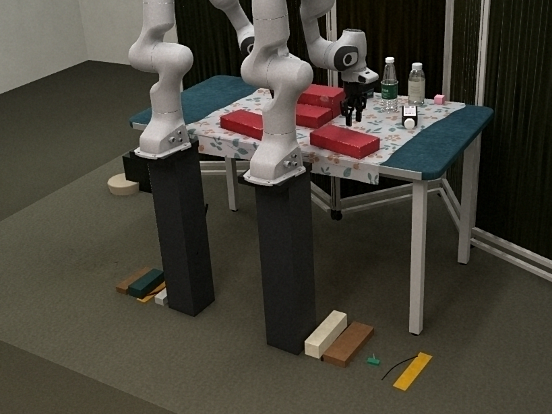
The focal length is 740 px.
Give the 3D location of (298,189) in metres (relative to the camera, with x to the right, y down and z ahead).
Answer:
(0.076, -0.060, 2.532)

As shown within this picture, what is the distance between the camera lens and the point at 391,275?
325.2 cm

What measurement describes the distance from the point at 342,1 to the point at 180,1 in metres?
0.976

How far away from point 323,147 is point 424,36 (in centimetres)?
109.7

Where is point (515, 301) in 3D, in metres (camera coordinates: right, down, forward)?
(0.967, 0.381, 3.035)

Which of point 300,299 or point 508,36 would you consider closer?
point 300,299

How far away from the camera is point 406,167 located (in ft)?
8.297

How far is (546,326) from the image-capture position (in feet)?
9.436

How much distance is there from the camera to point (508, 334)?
2.848m

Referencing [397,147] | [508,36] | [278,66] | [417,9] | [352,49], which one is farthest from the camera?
[417,9]

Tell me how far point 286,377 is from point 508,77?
1460mm

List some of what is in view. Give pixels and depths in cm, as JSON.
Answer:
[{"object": "red brick", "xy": [323, 139], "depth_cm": 269.1}, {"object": "clear water bottle", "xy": [391, 102], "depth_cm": 297.5}]

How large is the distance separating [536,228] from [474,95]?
0.617m

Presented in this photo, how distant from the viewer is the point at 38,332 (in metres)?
3.015

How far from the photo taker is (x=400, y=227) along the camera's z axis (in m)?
3.627

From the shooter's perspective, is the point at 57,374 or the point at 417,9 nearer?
the point at 57,374

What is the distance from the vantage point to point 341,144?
263.7 cm

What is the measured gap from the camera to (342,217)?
146.71 inches
